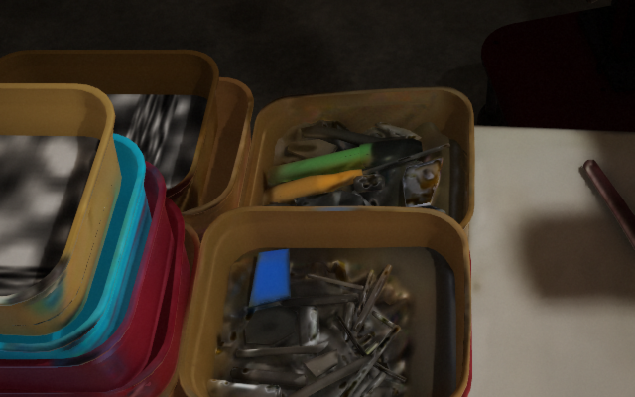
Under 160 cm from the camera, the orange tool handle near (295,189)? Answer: yes
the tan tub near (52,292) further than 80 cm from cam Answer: no
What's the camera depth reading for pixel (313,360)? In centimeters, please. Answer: That's 63.3 cm.
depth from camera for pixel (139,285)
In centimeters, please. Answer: About 52.7 cm from the camera.
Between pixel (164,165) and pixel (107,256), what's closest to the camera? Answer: Pixel (107,256) is closest.
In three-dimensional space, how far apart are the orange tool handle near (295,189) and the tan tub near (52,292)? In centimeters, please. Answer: 33.3 cm or so.
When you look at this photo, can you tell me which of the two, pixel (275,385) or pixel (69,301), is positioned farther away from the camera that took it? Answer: Probably pixel (275,385).
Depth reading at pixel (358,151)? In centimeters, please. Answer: Depth: 77.2 cm.
